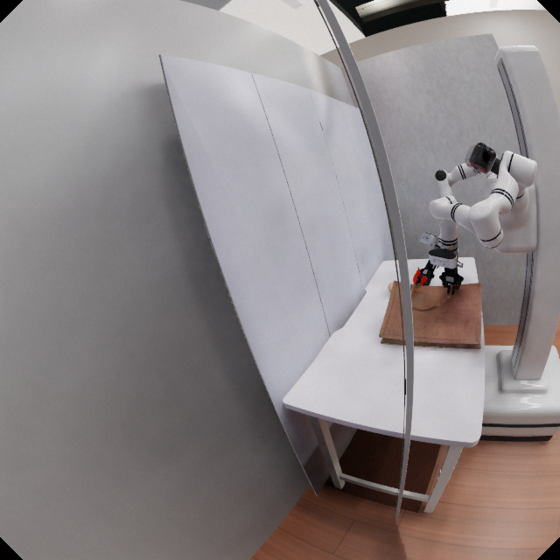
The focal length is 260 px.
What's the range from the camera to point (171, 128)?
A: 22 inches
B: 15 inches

A

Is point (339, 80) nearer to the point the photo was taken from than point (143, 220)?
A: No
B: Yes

A

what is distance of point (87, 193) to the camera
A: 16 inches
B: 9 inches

A

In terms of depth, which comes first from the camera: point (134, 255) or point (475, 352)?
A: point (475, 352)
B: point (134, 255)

B

